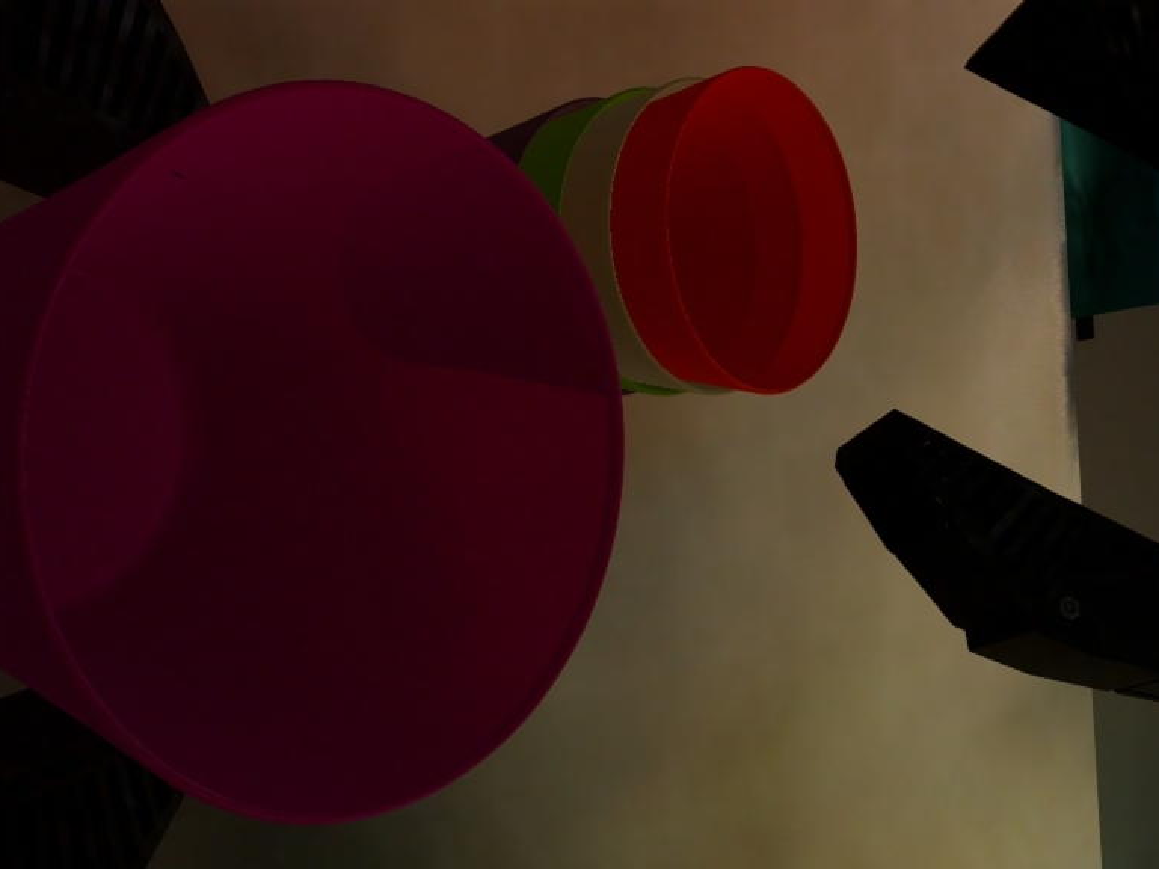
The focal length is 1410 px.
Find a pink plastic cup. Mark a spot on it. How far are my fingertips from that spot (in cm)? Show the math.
Where the fingertips would meet: pixel (160, 446), depth ≈ 20.3 cm
Pink plastic cup: pixel (406, 379), depth ≈ 20.2 cm
Forward = object depth − fingertip depth = 20.2 − 20.3 = -0.1 cm
Right of the fingertips ≈ 3.5 cm
Down from the fingertips ≈ -1.0 cm
Straight-line distance = √(forward² + right² + down²) = √((-0.1)² + 3.5² + (-1.0)²) = 3.6 cm
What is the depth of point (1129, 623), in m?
0.280
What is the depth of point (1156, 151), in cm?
34.7
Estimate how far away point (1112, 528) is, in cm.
28.6
